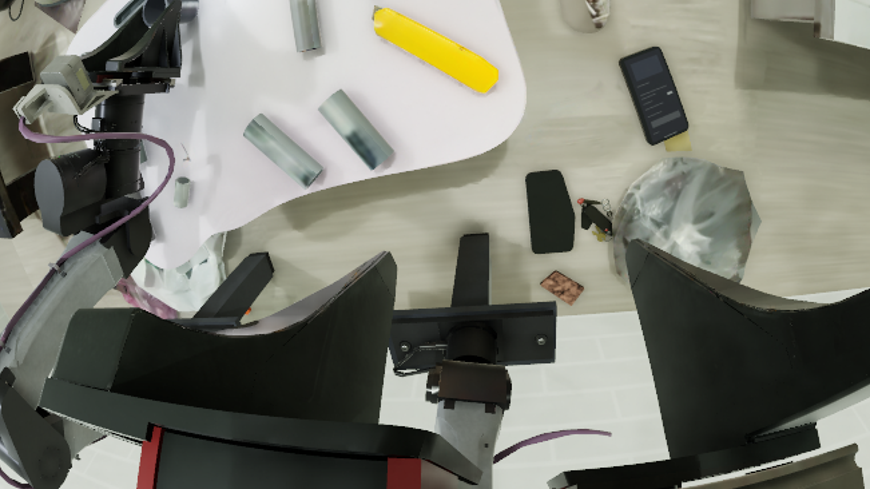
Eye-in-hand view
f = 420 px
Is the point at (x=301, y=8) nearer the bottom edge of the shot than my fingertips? no
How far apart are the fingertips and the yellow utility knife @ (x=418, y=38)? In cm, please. 30.6
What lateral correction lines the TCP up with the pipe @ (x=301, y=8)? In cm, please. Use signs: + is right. -18.5
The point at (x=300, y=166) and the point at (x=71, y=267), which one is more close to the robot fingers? point at (x=300, y=166)
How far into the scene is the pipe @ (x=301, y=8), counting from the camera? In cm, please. 31.5
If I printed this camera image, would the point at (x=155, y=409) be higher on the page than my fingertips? no
